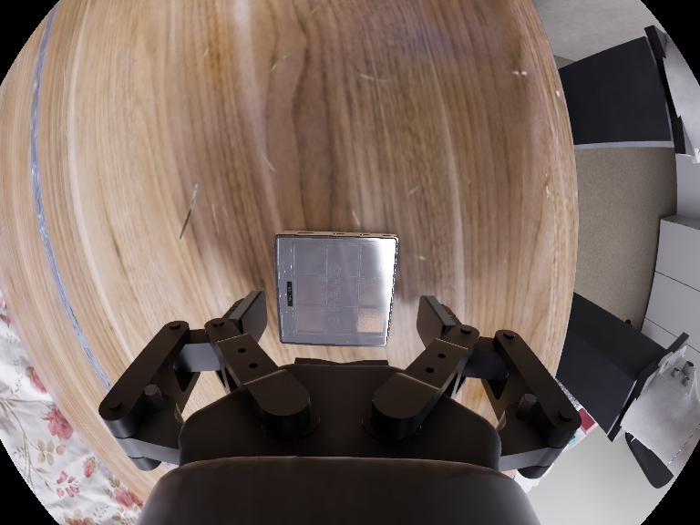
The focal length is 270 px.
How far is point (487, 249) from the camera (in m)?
0.159
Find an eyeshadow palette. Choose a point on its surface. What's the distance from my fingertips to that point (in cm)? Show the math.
Where the fingertips would meet: pixel (342, 305), depth ≈ 15.1 cm
Eyeshadow palette: pixel (320, 268), depth ≈ 14.6 cm
Forward = object depth - fingertip depth = 14.6 - 15.1 = -0.5 cm
Right of the fingertips ≈ -1.2 cm
Down from the fingertips ≈ -2.1 cm
Straight-line distance = √(forward² + right² + down²) = √((-0.5)² + (-1.2)² + (-2.1)²) = 2.5 cm
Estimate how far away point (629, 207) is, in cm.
100.6
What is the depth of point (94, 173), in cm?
13.5
